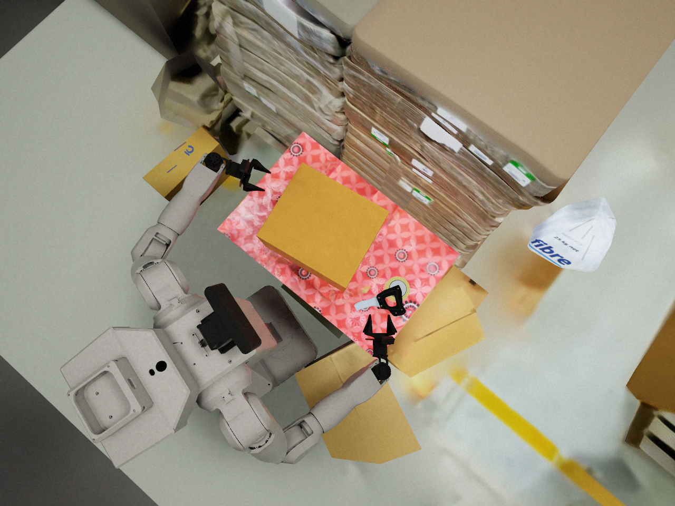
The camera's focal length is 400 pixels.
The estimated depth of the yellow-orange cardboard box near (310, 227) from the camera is 5.3 feet.
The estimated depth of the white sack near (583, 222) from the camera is 6.3 feet.
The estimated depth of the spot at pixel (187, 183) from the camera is 5.0 feet.
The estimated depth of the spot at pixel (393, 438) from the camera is 6.0 feet.
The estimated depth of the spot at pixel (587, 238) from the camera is 6.5 feet.
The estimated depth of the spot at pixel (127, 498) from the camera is 7.6 feet.
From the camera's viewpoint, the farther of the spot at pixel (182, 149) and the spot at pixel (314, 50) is the spot at pixel (182, 149).
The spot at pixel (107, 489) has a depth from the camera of 7.7 feet.
